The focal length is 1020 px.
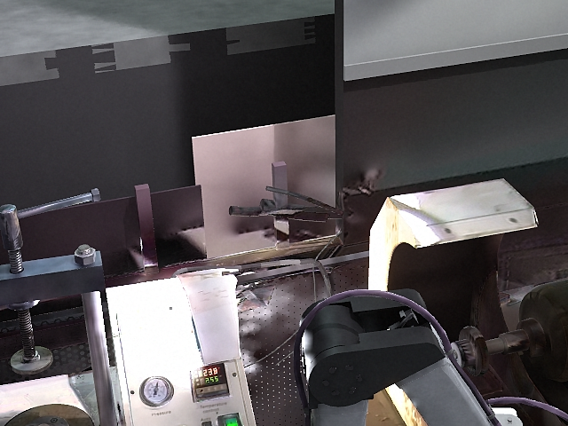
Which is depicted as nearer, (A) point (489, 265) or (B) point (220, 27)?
(A) point (489, 265)

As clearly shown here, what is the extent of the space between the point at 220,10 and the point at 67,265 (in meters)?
0.694

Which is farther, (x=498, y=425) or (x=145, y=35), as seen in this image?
(x=145, y=35)

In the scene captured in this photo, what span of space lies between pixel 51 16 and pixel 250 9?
1.193ft

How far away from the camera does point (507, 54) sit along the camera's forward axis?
163.0 cm

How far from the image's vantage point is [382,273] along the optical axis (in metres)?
1.552

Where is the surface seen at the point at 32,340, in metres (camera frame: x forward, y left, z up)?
(1.390, 0.344, -0.174)

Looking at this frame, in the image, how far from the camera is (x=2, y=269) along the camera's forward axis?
1.341 metres

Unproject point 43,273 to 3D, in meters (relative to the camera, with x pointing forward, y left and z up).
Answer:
(1.328, 0.315, -0.079)

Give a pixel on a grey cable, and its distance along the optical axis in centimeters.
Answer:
(246,266), 165.1 centimeters

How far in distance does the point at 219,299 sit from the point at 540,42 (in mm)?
661

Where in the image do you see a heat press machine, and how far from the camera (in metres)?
(170, 366), 1.464 metres

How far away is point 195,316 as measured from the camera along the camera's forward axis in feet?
4.933

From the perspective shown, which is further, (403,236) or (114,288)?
(114,288)

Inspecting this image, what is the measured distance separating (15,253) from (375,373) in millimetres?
588

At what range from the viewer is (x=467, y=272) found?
1670 millimetres

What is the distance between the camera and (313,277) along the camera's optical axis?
170.6 centimetres

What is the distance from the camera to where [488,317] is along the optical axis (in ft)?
5.389

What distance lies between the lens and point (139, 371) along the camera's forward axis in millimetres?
1456
